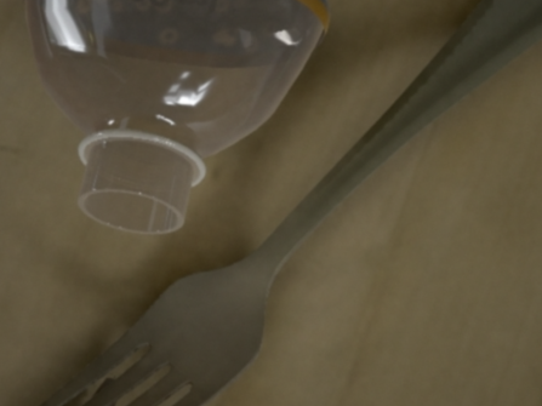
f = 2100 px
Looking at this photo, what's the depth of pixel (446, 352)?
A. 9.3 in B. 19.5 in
B
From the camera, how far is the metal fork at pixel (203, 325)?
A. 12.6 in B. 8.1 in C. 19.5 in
C
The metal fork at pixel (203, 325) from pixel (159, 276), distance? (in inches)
0.7 in
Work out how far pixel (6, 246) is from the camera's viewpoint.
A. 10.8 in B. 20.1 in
B
